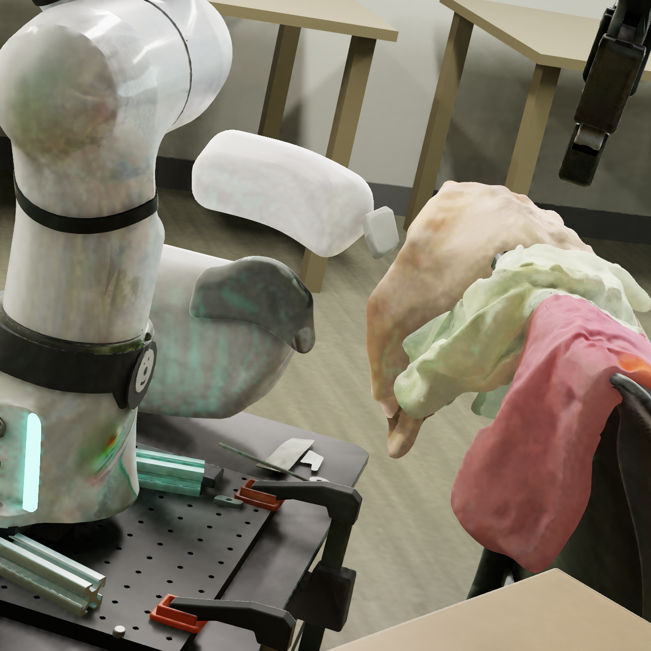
Which lies at the greater depth: the spot at pixel column 84, row 364 or the spot at pixel column 232, row 198?
(1) the spot at pixel column 232, row 198
(2) the spot at pixel column 84, row 364
(1)
From this vantage point, how far off is the spot at pixel column 604, row 295?
(1) 136cm
(2) 93cm
(3) 63cm
(4) 200cm
(1)
230cm — is the spot at pixel column 23, row 136 closer than that to the camera?
(1) Yes
(2) No
(1)
For my depth test, please say which of the spot at pixel column 95, row 507 and the spot at pixel column 54, row 107 is the farther object.
(1) the spot at pixel column 54, row 107
(2) the spot at pixel column 95, row 507
(2)
